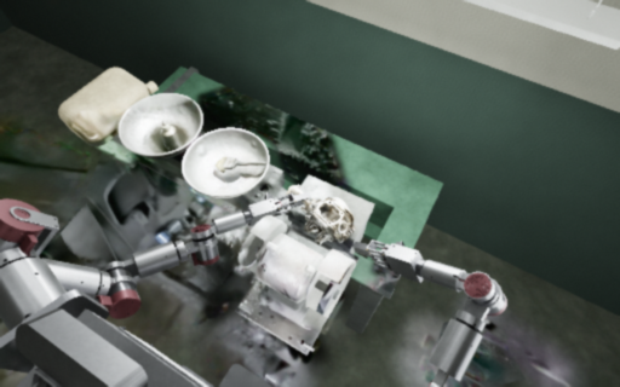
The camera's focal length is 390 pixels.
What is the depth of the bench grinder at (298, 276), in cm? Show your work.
True span ≈ 25.2 cm
Edge pixels: (256, 254), (338, 298)
Apparent span = √((338 - 256)² + (298 - 254)²) = 93 px
Distance = focal length × true span / apparent span = 390 × 25.2 / 93 = 105.7 cm
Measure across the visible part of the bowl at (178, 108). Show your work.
True span ≈ 31.1 cm
Edge pixels: (118, 125), (202, 125)
Apparent span = 202 - 118 = 84 px
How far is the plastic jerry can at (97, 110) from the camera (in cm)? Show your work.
True span ≈ 32.6 cm
Edge pixels: (75, 133), (133, 75)
Apparent span = √((133 - 75)² + (133 - 75)²) = 82 px
Distance = focal length × true span / apparent span = 390 × 32.6 / 82 = 155.0 cm
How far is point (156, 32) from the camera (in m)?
2.41
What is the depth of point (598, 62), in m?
1.28
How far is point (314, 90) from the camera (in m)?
2.08
